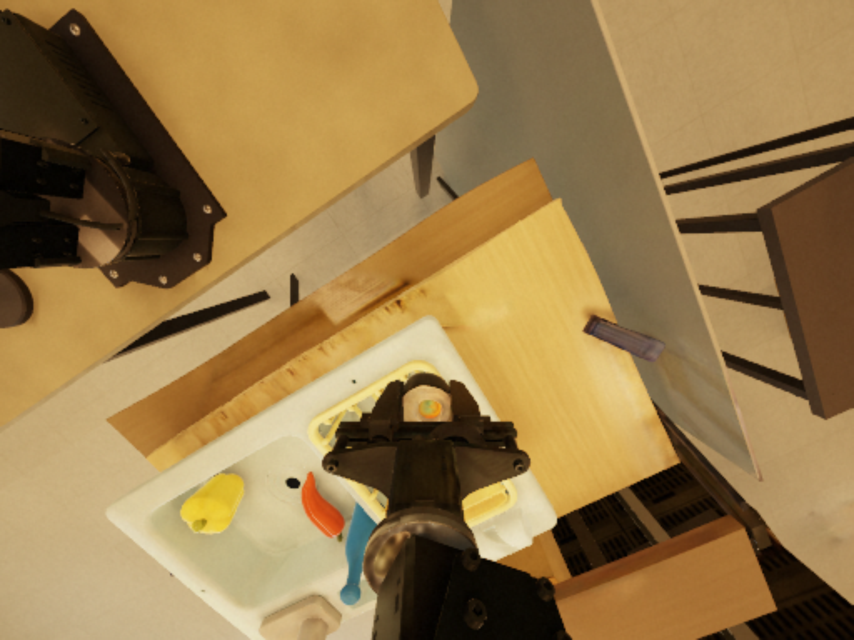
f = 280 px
Relative to the hand, does the yellow dish rack at pixel column 402, row 374 fall on the left or right? Tell me briefly.
Left, judging by the image.
How much more forward travel do the fingers need to be level with the yellow bell pepper at pixel column 197, row 510? A rough figure will do. Tell me briefly.
About 5 cm, forward only.
Lining up with the yellow bell pepper at pixel column 197, row 510 — what's the left/right and up/down move for the gripper? A rough figure will do. Reply in plain English.
Needs 24 cm left and 17 cm down to point at the yellow bell pepper at pixel column 197, row 510.
sideways + vertical offset from gripper axis to the red chili pepper at pixel column 332, row 525
A rough figure will do. Tell me briefly.
11 cm left and 22 cm down in the gripper's frame.
how much further forward from fingertips to the red chili pepper at pixel column 332, row 525
A rough figure will do. Tell me briefly.
Around 8 cm to go.
